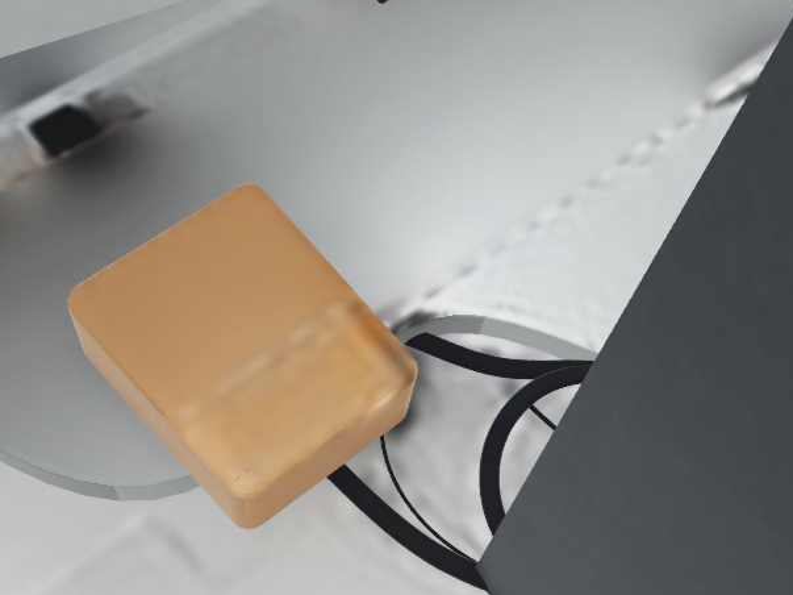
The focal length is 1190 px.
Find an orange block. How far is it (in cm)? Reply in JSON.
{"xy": [305, 365], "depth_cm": 45.0}
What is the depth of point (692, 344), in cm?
26.0
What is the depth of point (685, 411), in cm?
27.8
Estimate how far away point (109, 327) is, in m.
0.443
